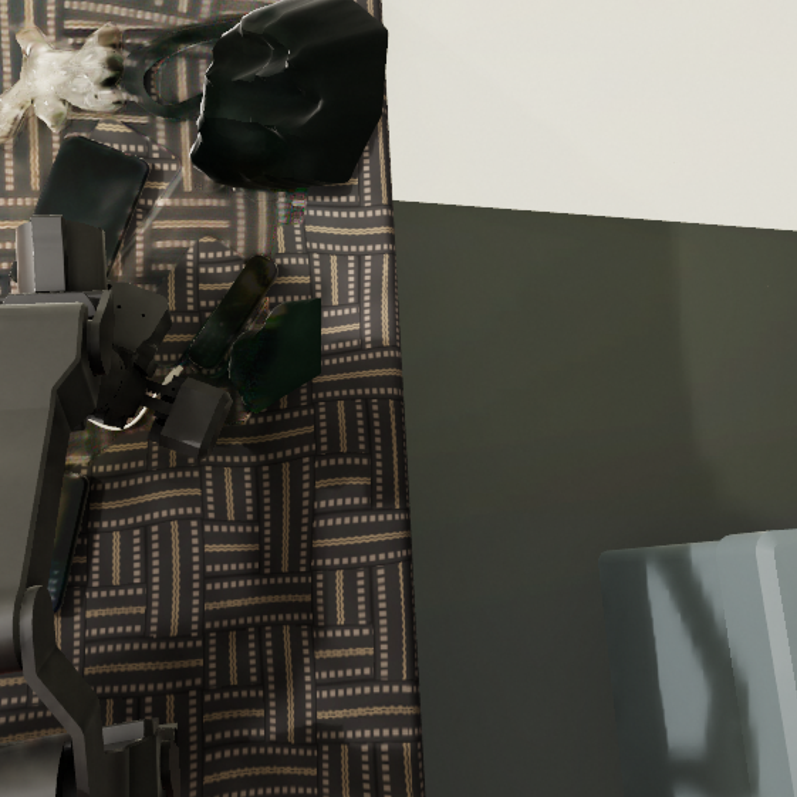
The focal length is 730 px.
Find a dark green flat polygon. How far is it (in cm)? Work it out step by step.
Position in the image: (267, 355)
Edge pixels: (231, 381), (320, 326)
Apparent size = √((320 − 231)² + (381 − 326)²) = 105 px
True size ≈ 10.5 cm
Distance = focal length × true size / apparent size = 730 × 10.5 / 105 = 73.0 cm
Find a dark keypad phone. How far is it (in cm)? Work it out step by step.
Position in the image: (220, 337)
Edge pixels: (198, 364), (269, 258)
Apparent size = √((269 − 198)² + (364 − 258)²) = 128 px
True size ≈ 13.1 cm
Distance = focal length × true size / apparent size = 730 × 13.1 / 128 = 74.7 cm
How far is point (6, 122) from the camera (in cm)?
73.0
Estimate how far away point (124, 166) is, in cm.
74.9
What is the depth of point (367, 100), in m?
0.794
